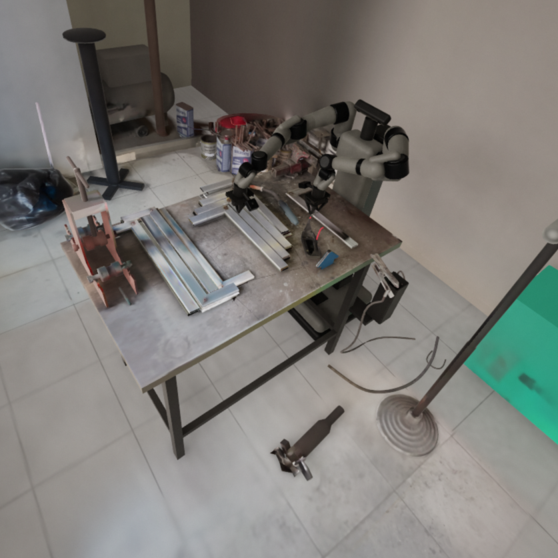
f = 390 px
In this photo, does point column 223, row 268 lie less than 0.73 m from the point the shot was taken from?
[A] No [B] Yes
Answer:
[A] No
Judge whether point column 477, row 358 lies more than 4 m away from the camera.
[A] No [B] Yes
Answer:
[A] No
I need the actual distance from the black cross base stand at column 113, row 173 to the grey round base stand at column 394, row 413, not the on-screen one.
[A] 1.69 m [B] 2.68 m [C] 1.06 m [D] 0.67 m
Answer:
[B] 2.68 m
